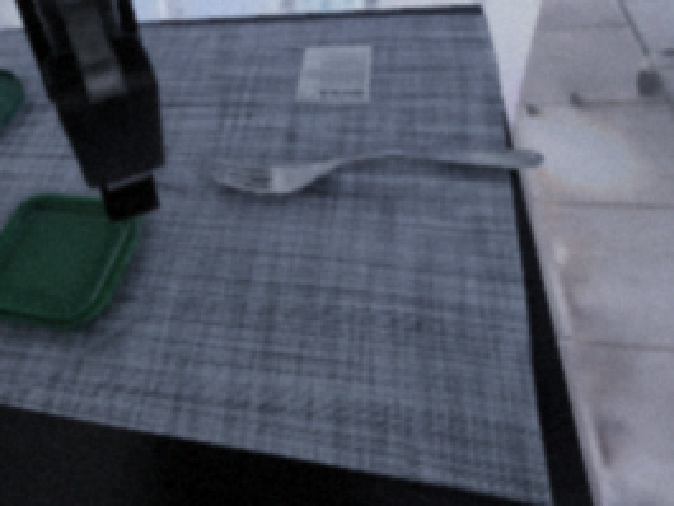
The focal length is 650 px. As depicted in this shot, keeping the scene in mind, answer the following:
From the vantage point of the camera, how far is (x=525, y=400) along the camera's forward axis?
299 mm

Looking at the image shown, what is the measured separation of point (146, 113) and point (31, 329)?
7.66 inches

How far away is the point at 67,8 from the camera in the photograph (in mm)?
157

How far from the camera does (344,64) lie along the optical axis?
1.481 feet

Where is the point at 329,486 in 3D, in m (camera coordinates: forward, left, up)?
(0.274, 0.007, -0.090)

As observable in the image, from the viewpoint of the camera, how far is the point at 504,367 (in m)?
0.308

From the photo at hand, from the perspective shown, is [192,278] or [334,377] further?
[192,278]

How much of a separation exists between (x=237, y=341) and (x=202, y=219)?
0.082 m

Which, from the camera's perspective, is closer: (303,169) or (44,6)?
(44,6)

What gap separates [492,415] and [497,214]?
0.366 ft

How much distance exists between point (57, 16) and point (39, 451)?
0.199 meters

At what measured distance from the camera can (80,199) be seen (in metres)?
0.358

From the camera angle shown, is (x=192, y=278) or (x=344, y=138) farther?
(x=344, y=138)

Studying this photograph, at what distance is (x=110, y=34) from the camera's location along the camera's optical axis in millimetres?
176

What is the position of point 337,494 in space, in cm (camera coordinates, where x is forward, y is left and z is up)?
(27.2, 0.4, -9.1)

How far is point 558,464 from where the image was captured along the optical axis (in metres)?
0.287

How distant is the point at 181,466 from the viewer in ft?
0.899
